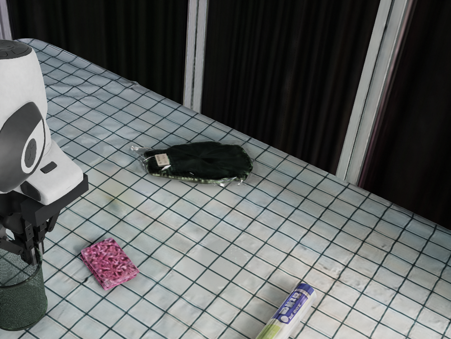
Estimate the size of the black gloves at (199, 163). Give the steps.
Physical size ≈ 23.4 cm
Endpoints: (141, 166), (255, 161)
Size in the image = √((255 - 141)² + (166 - 161)²) = 114 px
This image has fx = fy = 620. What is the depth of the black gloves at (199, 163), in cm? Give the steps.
Depth = focal length × physical size / size in the image = 620 × 23.4 / 114 = 127.3 cm
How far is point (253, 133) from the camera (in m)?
1.63
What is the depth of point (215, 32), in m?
1.67
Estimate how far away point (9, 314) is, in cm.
91.8
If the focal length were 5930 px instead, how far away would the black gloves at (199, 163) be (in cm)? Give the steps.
Depth = focal length × physical size / size in the image = 5930 × 23.4 / 114 = 1217.2 cm
